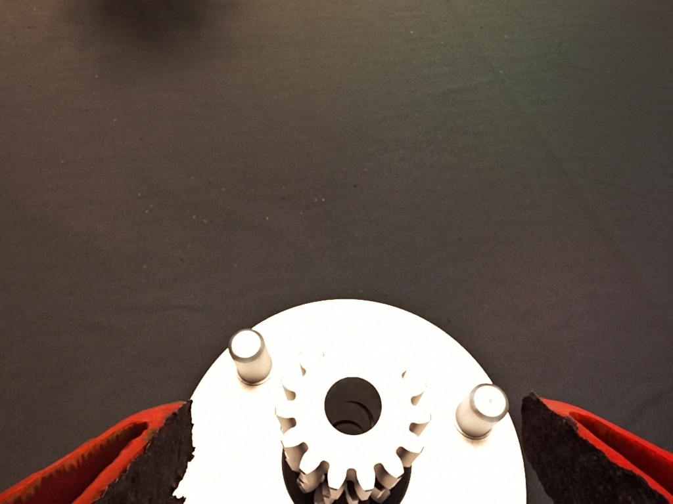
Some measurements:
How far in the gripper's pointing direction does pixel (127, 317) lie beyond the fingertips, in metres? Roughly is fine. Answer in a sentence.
The along-axis distance from the fingertips to pixel (127, 317) works out to 0.13 m.
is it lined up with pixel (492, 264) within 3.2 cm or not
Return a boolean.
false
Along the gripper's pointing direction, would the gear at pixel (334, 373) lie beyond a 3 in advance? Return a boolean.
false
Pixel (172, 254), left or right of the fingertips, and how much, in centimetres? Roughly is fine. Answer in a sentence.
The lateral offset of pixel (172, 254) from the gripper fingertips is 9 cm left.
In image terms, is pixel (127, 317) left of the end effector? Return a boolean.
true
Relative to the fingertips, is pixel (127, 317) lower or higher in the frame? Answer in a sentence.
In the frame, pixel (127, 317) appears higher than the fingertips.
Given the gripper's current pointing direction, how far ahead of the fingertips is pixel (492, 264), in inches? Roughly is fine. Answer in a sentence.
The gripper's remaining advance to be level with pixel (492, 264) is 6 in.
